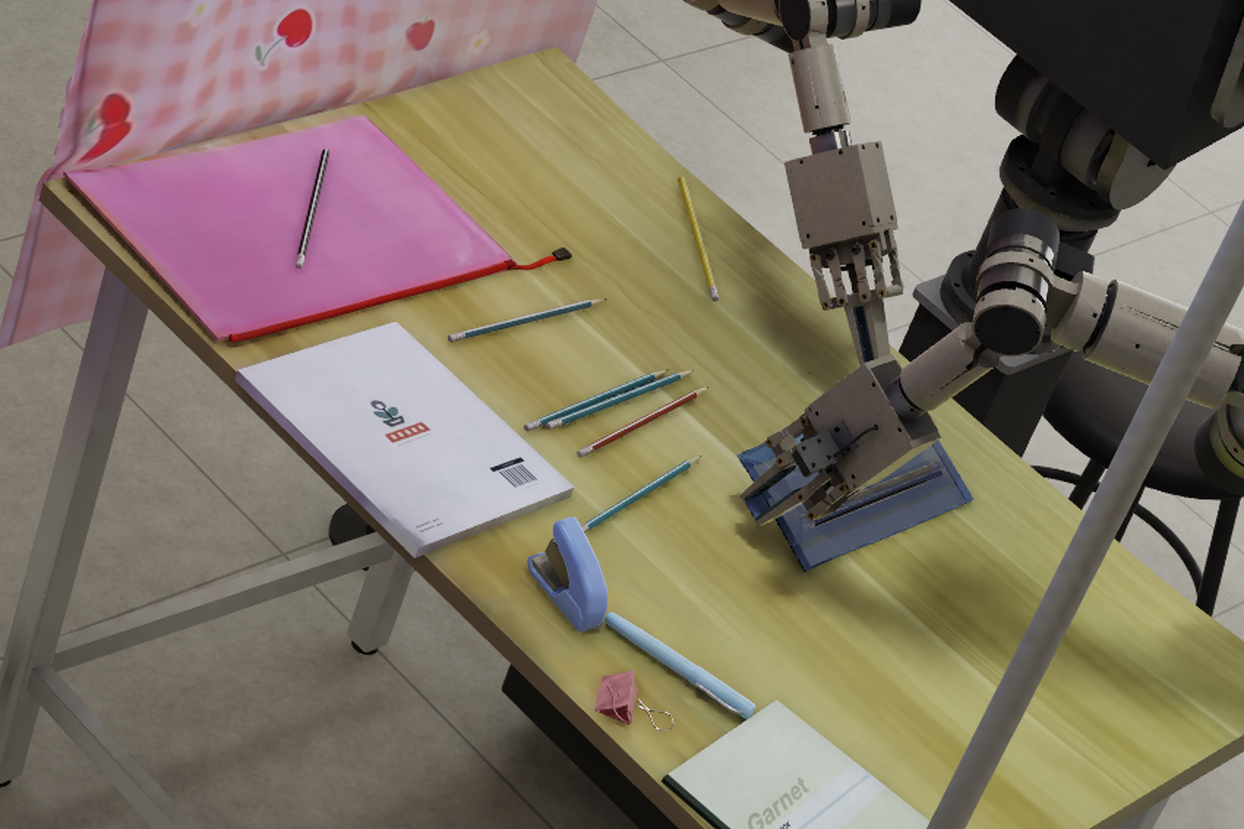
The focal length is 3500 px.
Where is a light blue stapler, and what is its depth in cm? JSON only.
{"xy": [581, 599], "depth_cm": 285.1}
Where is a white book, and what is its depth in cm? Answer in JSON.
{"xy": [343, 416], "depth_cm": 296.9}
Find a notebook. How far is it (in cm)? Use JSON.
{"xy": [796, 794], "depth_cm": 277.9}
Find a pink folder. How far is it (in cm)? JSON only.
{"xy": [169, 211], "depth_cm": 313.2}
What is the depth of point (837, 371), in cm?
325.4
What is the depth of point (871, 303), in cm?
313.6
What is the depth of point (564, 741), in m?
3.76
